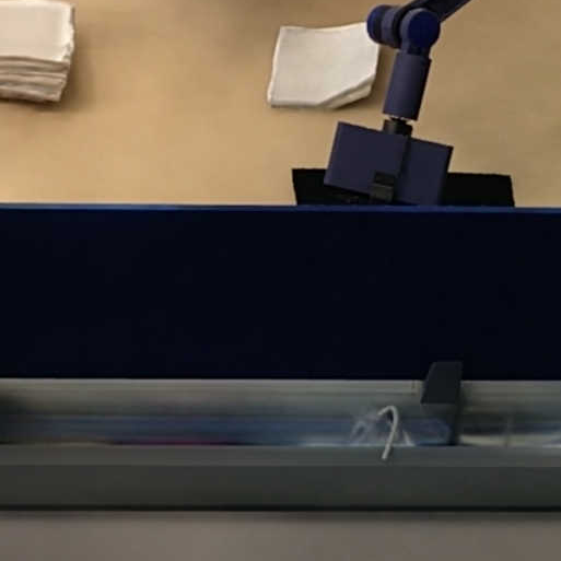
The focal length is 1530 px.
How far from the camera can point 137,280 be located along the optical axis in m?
1.665

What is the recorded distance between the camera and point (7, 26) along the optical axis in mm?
2175

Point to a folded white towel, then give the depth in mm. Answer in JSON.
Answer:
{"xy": [346, 72], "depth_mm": 2230}

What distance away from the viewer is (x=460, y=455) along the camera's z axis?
1835 mm

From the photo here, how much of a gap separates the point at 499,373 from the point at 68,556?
554mm

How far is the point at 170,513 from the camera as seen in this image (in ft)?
6.135

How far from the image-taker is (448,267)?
169.0cm

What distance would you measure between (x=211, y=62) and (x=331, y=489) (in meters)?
0.705

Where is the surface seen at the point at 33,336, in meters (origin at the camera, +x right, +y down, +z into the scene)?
(-0.280, 0.064, 1.727)

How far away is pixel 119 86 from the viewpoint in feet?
7.249

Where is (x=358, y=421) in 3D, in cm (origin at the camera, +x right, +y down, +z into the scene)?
(9.0, 16.6, 183.6)

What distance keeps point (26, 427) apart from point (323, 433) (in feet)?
1.138

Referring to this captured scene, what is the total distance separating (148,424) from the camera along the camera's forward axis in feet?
5.898

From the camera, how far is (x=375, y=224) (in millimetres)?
1624
